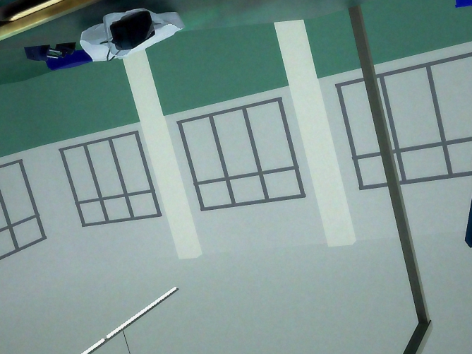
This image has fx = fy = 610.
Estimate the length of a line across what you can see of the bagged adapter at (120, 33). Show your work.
True size ≈ 12.3 cm
Edge pixels: (86, 52), (163, 12)
Size in the image = sqrt((163 - 86)^2 + (52 - 12)^2) = 87 px
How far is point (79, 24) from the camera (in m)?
0.78
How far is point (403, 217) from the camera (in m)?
1.99
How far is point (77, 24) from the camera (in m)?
0.78
